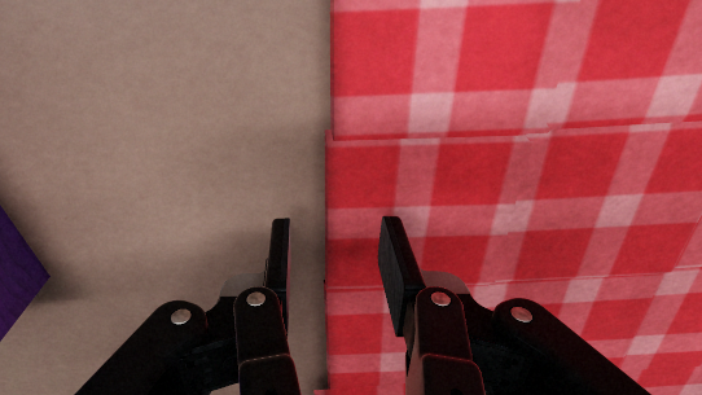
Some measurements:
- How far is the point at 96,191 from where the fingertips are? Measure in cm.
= 9.4
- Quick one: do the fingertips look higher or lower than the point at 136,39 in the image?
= lower
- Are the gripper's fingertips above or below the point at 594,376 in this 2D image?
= above
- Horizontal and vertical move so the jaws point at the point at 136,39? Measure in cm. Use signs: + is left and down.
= +6.5, -6.8
